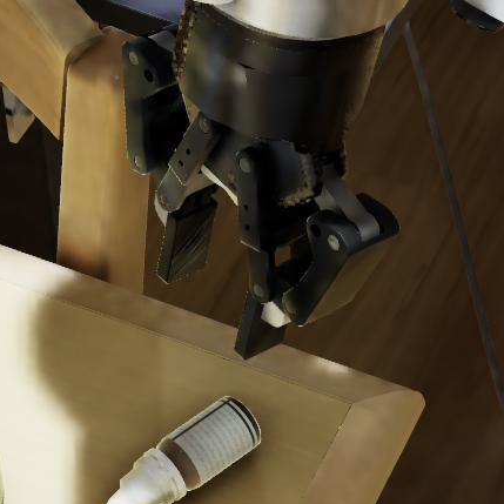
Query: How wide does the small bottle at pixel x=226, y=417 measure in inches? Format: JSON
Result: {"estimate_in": 1.0}
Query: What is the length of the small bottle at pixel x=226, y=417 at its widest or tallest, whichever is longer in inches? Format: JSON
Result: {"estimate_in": 1.6}
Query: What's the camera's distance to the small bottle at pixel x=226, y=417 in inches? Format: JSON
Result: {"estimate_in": 41.6}
